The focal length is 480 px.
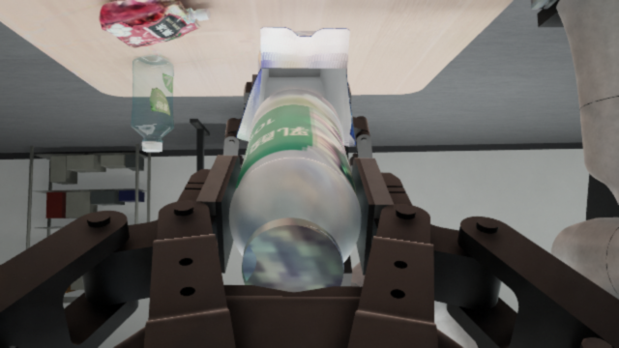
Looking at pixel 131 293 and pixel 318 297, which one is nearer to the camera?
pixel 318 297

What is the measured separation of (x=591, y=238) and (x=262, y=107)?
21.48 inches

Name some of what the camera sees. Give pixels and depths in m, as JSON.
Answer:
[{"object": "red jelly drink pouch", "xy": [157, 14], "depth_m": 0.593}, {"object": "white bottle", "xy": [291, 215], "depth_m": 0.119}, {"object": "clear bottle", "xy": [151, 110], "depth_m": 0.786}]

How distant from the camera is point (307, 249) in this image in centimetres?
11.3

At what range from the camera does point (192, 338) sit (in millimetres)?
66

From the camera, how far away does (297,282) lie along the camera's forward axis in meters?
0.117

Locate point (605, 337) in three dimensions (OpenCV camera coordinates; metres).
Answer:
(0.049, 0.027, 0.079)

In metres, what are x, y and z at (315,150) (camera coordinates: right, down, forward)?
(0.002, -0.007, 0.143)

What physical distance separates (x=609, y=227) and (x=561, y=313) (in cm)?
58.3

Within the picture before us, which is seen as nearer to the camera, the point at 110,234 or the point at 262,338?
the point at 262,338

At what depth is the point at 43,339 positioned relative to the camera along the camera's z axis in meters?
0.091

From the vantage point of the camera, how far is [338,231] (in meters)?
0.123

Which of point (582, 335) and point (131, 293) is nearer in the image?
point (582, 335)

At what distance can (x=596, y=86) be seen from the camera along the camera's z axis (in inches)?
22.43

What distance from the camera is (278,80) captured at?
1.570 feet

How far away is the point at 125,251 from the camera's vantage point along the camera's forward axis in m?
0.109

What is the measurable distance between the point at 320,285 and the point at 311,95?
106mm
